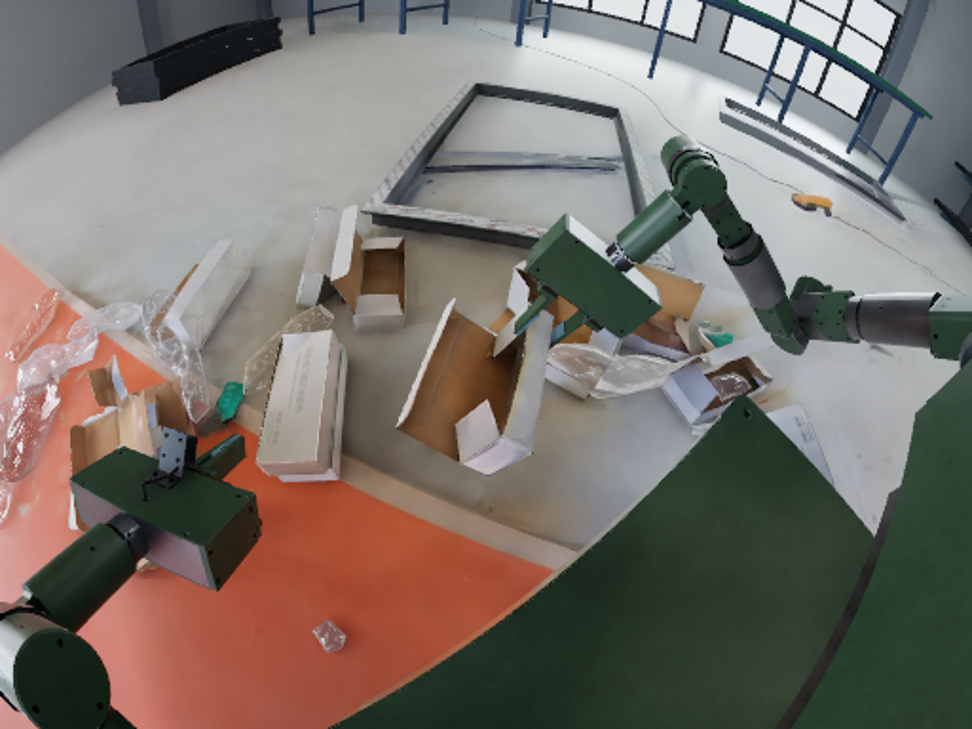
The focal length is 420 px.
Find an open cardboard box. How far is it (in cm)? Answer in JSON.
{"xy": [490, 374], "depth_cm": 58.9}
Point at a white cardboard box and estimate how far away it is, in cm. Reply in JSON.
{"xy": [335, 467], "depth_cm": 55.3}
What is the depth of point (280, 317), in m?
0.75
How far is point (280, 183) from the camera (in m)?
1.06
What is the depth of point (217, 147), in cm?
124.2
